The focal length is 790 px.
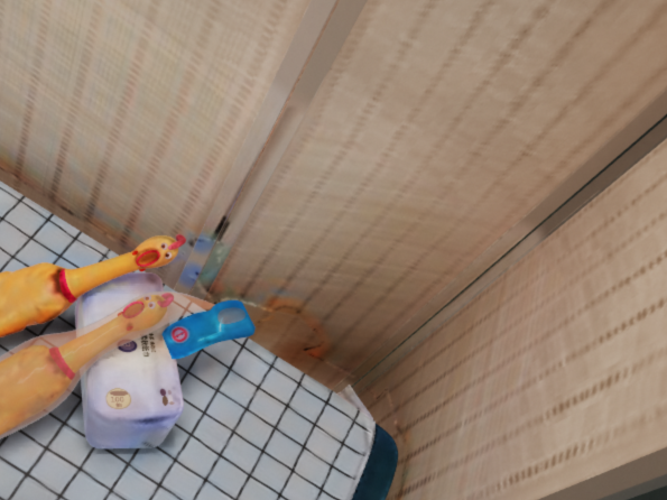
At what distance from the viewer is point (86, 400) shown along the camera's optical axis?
89.5 cm

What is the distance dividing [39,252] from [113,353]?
0.218 metres

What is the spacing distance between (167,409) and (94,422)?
0.086 meters

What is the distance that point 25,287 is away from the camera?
35.44 inches

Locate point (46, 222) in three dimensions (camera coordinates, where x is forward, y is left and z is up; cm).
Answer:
(106.4, 40.1, 3.8)

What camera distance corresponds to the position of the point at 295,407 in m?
1.078

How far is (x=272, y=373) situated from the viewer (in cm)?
109.1

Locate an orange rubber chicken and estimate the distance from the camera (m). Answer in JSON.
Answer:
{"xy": [33, 302], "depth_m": 0.901}

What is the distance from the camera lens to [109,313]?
94.0cm

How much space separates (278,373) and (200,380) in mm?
116

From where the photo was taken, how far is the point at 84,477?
90.7 cm

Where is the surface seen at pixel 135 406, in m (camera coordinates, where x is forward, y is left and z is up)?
(0.895, 0.232, -0.183)

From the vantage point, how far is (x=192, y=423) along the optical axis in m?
1.002

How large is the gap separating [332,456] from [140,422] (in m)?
0.286

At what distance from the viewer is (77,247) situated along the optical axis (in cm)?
106.5
